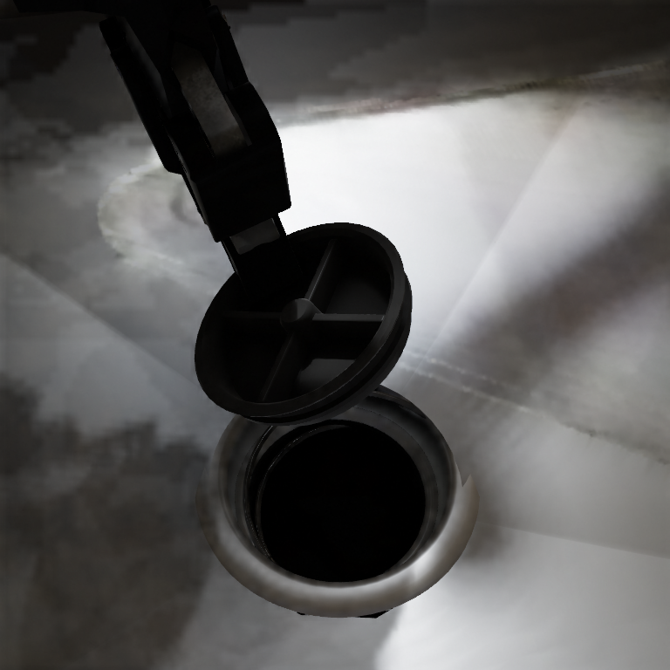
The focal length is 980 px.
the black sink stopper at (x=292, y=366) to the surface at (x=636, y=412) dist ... 16.3 centimetres
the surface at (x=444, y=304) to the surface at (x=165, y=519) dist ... 15.2 centimetres
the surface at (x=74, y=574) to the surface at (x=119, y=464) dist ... 4.6 centimetres
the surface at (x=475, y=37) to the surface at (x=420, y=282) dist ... 14.8 centimetres
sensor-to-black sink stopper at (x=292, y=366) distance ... 33.0 centimetres
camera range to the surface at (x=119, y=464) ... 38.7 centimetres
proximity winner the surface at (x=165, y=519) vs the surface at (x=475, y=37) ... The surface at (x=165, y=519)
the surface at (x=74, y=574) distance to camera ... 36.5 centimetres
